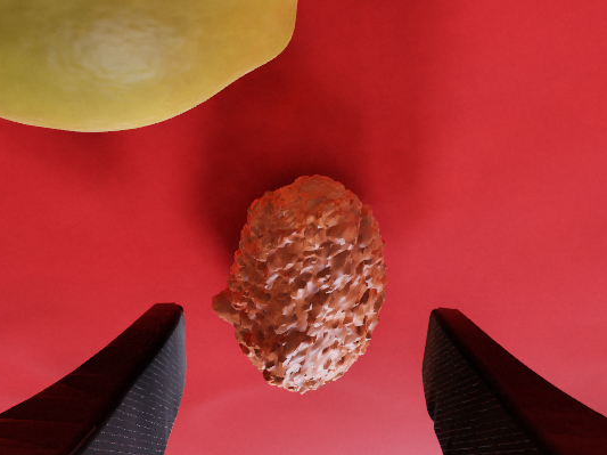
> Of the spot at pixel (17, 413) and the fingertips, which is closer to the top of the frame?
the fingertips
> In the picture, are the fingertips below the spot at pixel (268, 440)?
no
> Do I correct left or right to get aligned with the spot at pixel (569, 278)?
right
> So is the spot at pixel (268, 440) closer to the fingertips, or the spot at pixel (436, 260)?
the spot at pixel (436, 260)
